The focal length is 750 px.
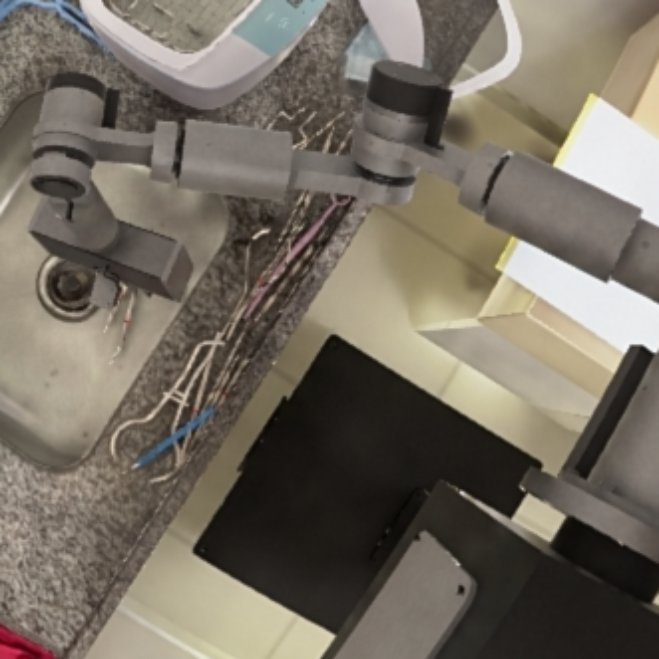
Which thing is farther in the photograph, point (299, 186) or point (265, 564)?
point (265, 564)

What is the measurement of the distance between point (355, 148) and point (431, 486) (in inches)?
36.47

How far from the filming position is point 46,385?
0.919m

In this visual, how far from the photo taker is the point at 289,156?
1.990ft

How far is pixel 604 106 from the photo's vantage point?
0.965 meters

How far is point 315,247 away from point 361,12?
0.292 meters

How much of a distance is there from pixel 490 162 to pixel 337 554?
1.004 meters

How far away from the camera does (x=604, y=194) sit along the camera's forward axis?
543 mm

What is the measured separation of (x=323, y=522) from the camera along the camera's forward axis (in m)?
1.395

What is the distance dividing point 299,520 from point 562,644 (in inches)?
42.04

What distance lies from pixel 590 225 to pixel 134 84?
54.9 centimetres

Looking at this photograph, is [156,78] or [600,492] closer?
[600,492]

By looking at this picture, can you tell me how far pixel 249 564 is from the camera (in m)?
1.381

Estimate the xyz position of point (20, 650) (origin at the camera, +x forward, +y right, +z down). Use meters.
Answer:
(0.775, -0.354, 0.381)

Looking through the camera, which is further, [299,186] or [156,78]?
[156,78]

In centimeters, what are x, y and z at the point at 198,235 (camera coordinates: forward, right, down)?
(93.9, -16.7, -11.8)

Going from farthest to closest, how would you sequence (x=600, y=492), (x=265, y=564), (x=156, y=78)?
(x=265, y=564) → (x=156, y=78) → (x=600, y=492)

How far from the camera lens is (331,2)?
0.840 meters

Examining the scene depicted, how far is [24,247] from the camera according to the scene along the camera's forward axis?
0.923 m

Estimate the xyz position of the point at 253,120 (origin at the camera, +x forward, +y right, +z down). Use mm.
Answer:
(830, -87, -237)

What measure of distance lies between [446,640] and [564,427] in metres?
1.481

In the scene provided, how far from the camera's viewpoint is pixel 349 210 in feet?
2.689

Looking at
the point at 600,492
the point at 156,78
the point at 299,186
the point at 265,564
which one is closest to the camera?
the point at 600,492
